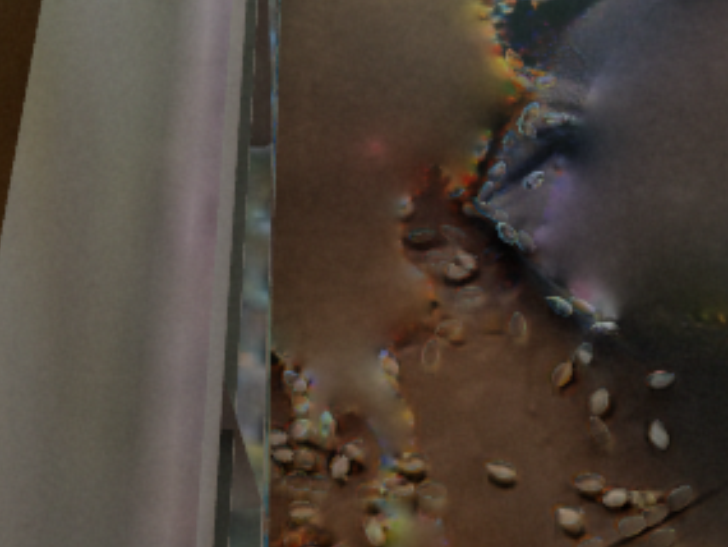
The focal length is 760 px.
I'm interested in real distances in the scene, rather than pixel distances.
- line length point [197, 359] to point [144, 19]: 2.2 centimetres
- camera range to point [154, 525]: 3.4 centimetres
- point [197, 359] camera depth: 3.8 centimetres
